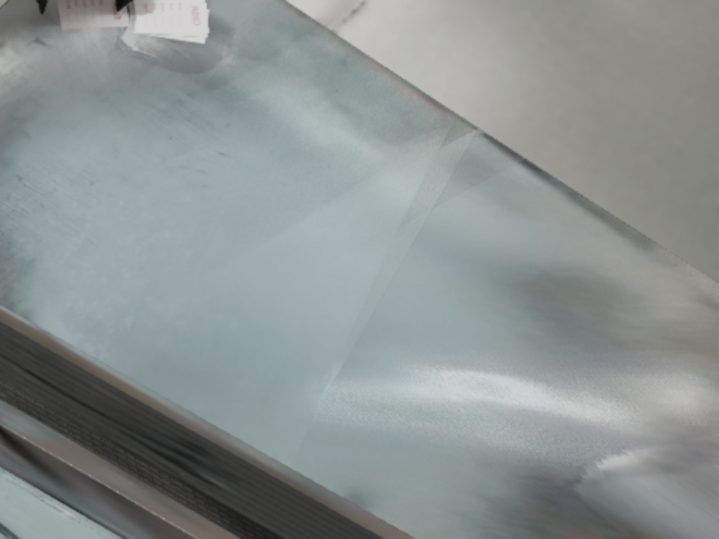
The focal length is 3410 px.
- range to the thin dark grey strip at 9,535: 4.00 m
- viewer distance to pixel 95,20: 4.47 m
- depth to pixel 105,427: 3.98 m
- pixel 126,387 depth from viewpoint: 4.05 m
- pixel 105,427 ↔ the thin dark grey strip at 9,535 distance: 0.17 m
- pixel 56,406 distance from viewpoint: 3.99 m
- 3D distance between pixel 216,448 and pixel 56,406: 0.19 m
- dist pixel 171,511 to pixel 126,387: 0.18 m
